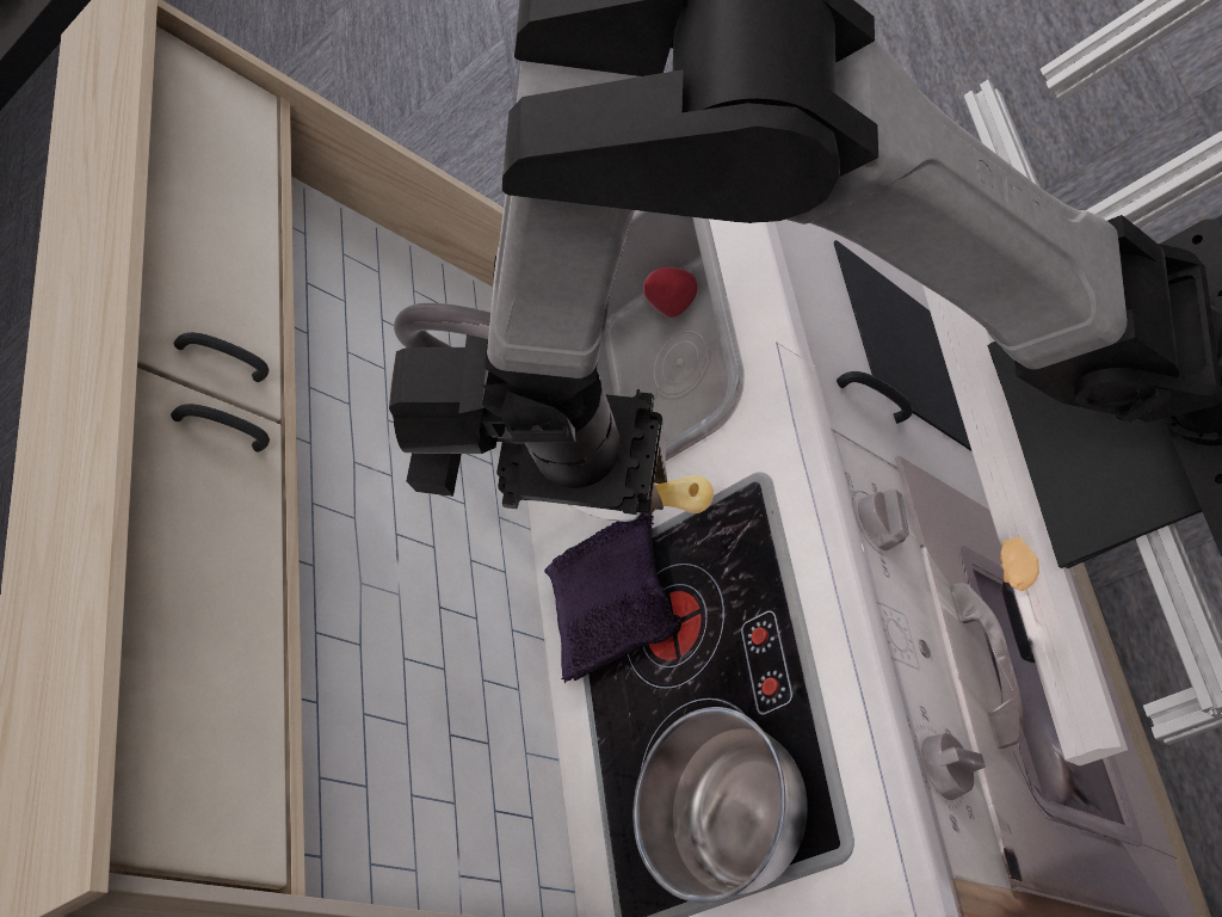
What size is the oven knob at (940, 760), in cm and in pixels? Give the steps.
Actual span ≈ 4.2 cm
Edges: (921, 748), (973, 783)
Span in the image = √((973 - 921)² + (783 - 748)²) = 63 px
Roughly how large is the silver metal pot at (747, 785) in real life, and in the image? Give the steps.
Actual span ≈ 11.9 cm
Edges: (651, 873), (780, 745)
Span in the image = √((780 - 651)² + (873 - 745)²) = 182 px
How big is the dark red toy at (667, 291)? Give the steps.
Actual span ≈ 4.3 cm
Edges: (653, 306), (688, 271)
Span in the image = √((688 - 653)² + (306 - 271)²) = 49 px
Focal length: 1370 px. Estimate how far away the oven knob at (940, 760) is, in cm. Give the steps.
Distance from the camera = focal length · actual span / span in the image = 1370 · 4.2 / 63 = 91.3 cm
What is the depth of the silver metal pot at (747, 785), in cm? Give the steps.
Distance from the camera = focal length · actual span / span in the image = 1370 · 11.9 / 182 = 89.6 cm
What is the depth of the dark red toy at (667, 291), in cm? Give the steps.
Distance from the camera = focal length · actual span / span in the image = 1370 · 4.3 / 49 = 120.2 cm
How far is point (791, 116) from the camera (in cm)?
48.0
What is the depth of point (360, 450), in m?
1.015
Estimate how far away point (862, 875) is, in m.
0.825
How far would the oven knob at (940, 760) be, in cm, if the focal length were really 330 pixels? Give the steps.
Distance from the camera = focal length · actual span / span in the image = 330 · 4.2 / 63 = 22.0 cm
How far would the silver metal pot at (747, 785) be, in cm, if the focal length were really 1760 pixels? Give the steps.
Distance from the camera = focal length · actual span / span in the image = 1760 · 11.9 / 182 = 115.1 cm
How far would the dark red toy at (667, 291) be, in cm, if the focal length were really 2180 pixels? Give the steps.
Distance from the camera = focal length · actual span / span in the image = 2180 · 4.3 / 49 = 191.3 cm
